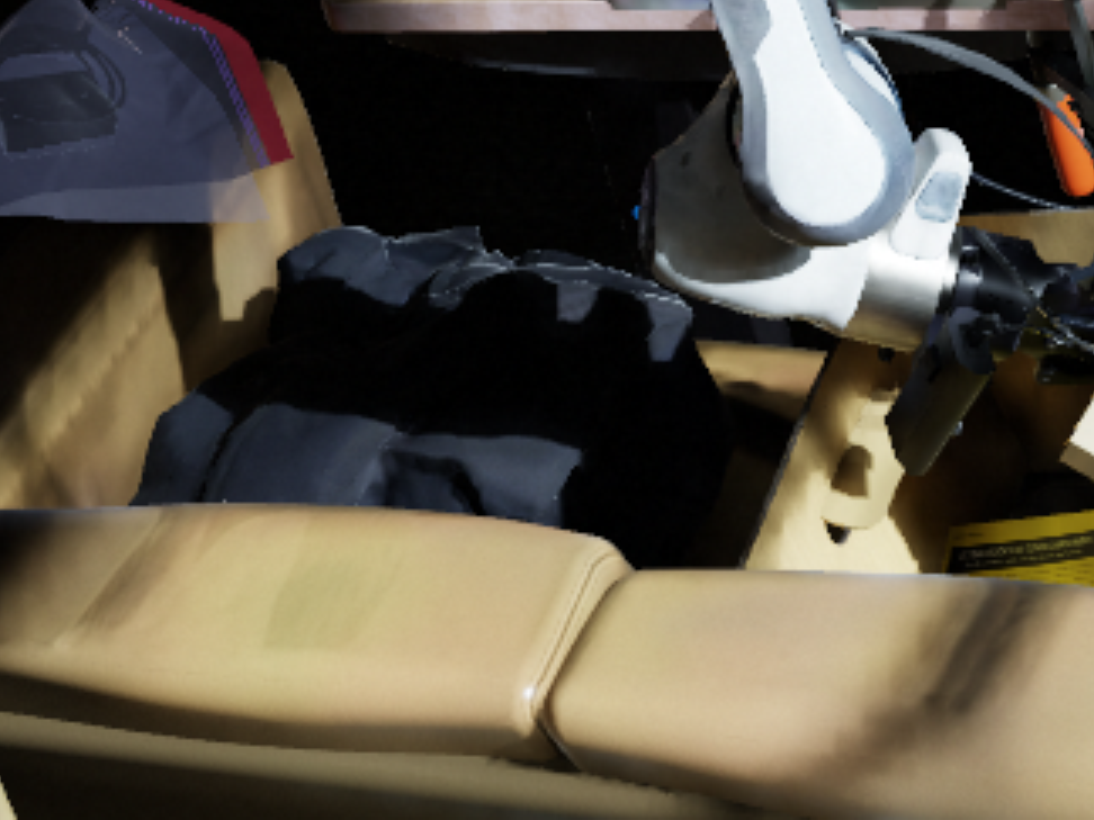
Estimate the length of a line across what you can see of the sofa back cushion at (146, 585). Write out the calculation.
True span ≈ 13.4 cm
Opposite edges: (140, 731), (150, 506)
Span in pixels = √((150 - 140)² + (731 - 506)²) = 225 px
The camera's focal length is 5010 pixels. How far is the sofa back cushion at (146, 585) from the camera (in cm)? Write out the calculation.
Depth = focal length × true span / span in pixels = 5010 × 13.4 / 225 = 298.4 cm
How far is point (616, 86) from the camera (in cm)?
347.3
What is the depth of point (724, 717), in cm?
259.0
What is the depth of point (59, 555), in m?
2.86
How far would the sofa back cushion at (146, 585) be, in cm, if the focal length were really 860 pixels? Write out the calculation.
Depth = focal length × true span / span in pixels = 860 × 13.4 / 225 = 51.2 cm
